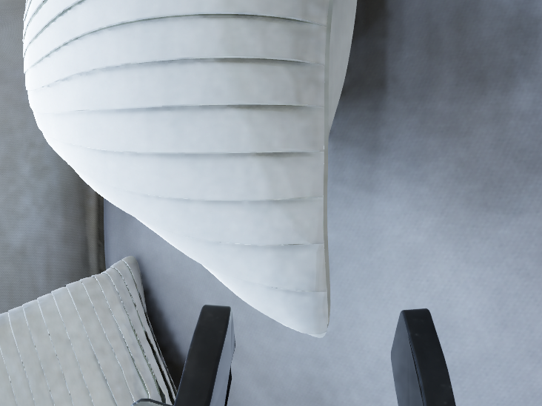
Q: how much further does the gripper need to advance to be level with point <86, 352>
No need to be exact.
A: 2 in.
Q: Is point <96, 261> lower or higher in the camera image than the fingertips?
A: In the camera image, point <96, 261> appears higher than the fingertips.
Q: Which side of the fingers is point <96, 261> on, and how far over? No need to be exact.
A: 9 in to the left, more or less.
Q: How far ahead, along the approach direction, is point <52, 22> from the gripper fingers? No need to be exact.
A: Point <52, 22> is 3 in ahead.
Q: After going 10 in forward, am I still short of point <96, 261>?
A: Nope
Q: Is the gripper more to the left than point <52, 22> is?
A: Nope
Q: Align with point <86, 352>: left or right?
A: Should be left.
